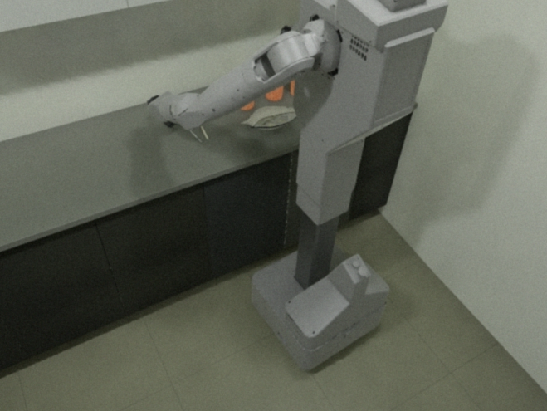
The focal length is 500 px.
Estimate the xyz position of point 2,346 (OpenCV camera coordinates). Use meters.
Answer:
(-1.160, 0.605, 2.188)

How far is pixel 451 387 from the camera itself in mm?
2391

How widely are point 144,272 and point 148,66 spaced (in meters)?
0.947

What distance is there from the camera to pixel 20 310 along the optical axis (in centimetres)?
209.8

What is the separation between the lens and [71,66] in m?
2.130

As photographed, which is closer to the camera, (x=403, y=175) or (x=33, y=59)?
(x=33, y=59)

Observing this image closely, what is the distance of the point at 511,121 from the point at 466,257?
32.09 inches

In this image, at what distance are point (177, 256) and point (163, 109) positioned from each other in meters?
0.816

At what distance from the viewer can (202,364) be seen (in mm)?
2432

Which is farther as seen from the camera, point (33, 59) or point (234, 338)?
point (234, 338)

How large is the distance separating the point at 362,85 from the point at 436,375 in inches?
64.36

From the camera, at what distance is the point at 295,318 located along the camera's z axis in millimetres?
2209

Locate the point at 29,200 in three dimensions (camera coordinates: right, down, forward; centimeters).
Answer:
(-94.3, -2.0, 196.2)

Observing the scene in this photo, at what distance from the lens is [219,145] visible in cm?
222.7

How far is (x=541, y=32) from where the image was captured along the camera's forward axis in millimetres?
1782

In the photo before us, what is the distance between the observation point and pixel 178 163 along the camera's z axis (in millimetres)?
2136

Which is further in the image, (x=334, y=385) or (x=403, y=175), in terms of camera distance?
(x=403, y=175)
